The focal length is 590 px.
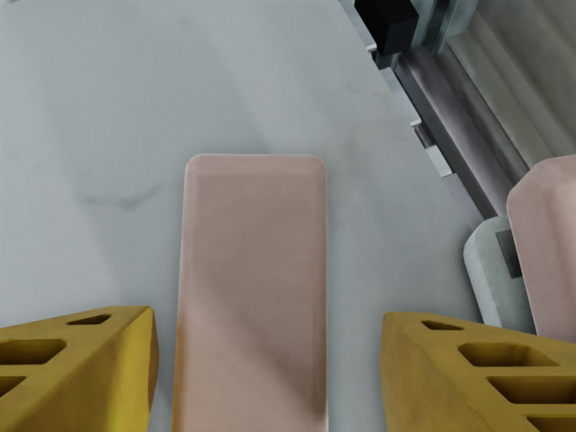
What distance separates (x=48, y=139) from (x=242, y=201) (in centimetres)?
7.8

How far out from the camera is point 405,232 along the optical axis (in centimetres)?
14.2

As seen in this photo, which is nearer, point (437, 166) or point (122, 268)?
point (122, 268)

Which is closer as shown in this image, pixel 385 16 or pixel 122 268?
pixel 122 268

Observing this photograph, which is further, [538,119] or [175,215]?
[538,119]

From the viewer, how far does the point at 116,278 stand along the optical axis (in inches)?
5.41

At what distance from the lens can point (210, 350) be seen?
9.4cm

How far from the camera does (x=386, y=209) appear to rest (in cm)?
14.4

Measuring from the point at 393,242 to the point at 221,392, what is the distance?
6.4cm

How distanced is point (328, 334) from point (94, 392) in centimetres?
6.9

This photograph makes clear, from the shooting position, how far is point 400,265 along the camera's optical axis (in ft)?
0.454

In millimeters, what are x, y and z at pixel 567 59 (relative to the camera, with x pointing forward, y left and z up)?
(183, -87, 49)

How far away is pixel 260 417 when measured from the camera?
92 mm

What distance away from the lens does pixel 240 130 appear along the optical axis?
0.501 feet

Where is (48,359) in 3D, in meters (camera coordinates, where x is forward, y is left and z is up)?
(0.079, 0.032, -0.019)

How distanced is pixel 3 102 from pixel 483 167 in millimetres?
147

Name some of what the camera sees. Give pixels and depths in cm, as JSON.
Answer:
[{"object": "pink stapler", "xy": [269, 215], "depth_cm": 9.9}]

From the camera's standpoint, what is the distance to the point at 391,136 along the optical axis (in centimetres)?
15.2
